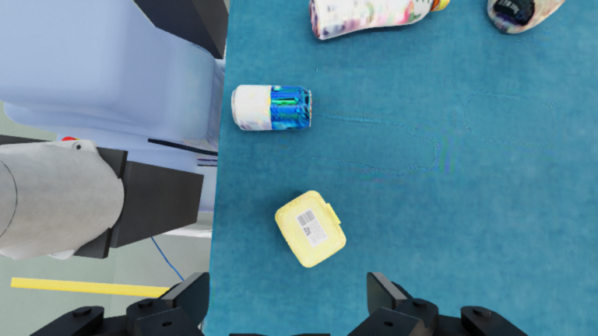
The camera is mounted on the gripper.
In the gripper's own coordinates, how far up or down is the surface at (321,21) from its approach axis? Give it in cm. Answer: It's 31.1 cm up.
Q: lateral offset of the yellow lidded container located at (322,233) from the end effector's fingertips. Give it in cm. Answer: 3.8 cm to the right or so.
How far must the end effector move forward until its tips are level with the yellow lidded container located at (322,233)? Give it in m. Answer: Looks like 0.193 m.
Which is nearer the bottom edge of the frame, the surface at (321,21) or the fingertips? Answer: The fingertips are closer to the bottom edge than the surface at (321,21).
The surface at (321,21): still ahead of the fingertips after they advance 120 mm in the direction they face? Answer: Yes
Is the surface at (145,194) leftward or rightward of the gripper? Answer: Left, no doubt.
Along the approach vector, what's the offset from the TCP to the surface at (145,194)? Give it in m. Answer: 0.314 m along the approach axis.
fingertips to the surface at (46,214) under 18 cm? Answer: No
